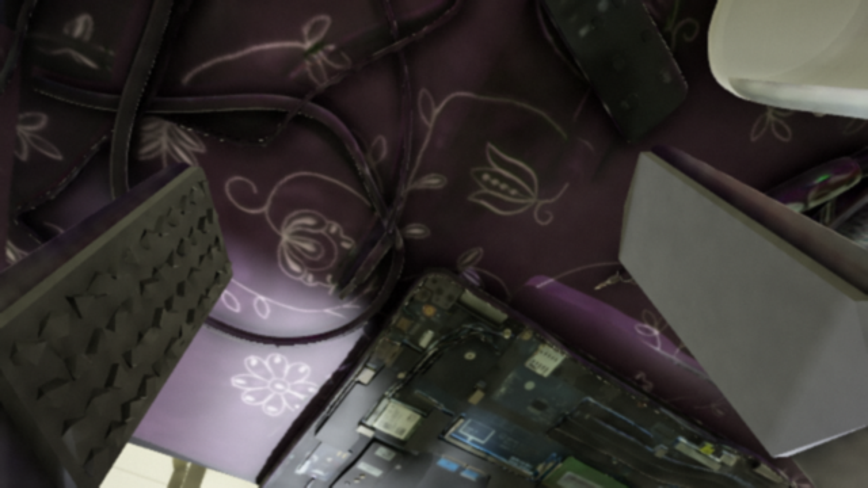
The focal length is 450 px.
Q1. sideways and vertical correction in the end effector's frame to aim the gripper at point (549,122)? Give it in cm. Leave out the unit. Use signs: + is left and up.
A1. -6.3, -1.5

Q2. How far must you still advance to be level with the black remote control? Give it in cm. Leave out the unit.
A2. 12.6

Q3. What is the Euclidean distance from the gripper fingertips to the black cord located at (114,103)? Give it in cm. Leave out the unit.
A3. 17.8

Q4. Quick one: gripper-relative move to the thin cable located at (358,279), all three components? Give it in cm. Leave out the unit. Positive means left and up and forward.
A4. 3.3, -8.9, 11.2

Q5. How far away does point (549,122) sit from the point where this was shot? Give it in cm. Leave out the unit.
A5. 21.7

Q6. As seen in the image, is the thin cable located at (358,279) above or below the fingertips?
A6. below

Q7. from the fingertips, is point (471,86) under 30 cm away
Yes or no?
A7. yes

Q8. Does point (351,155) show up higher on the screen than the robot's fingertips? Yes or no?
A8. yes

